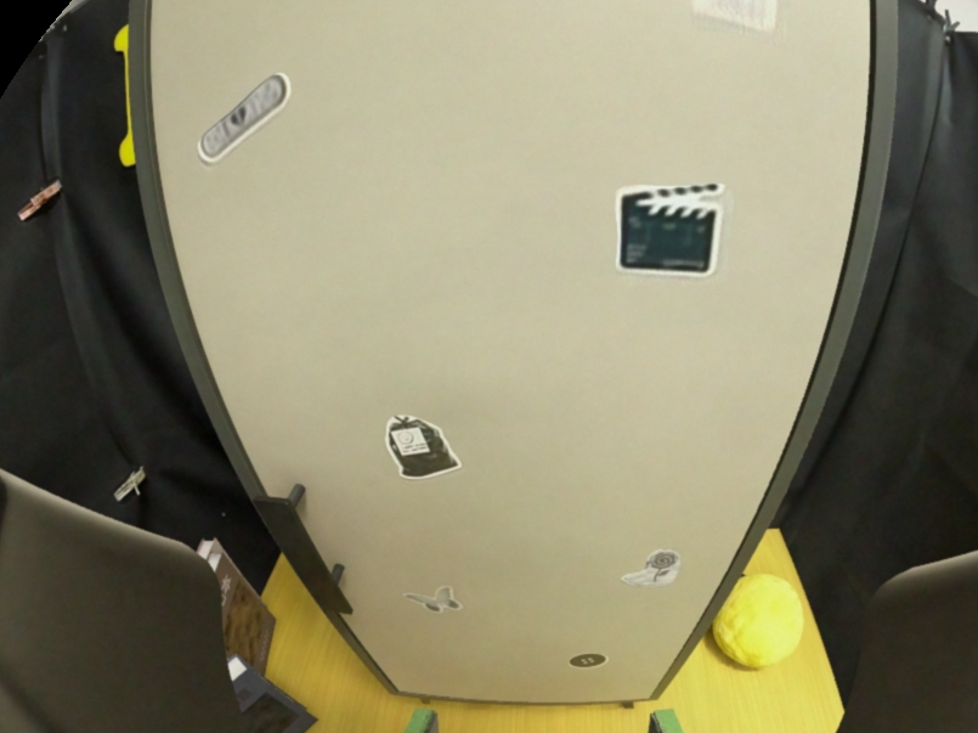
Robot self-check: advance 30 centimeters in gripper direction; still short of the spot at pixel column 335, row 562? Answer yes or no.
no
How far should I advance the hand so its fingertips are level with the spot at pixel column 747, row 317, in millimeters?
54 millimeters in the pointing direction.
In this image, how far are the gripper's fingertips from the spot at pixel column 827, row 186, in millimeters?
Estimated at 263 millimeters.
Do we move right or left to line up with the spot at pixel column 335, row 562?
Left, no doubt.
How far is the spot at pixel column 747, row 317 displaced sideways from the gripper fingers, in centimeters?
From here, 10.3 centimeters right.
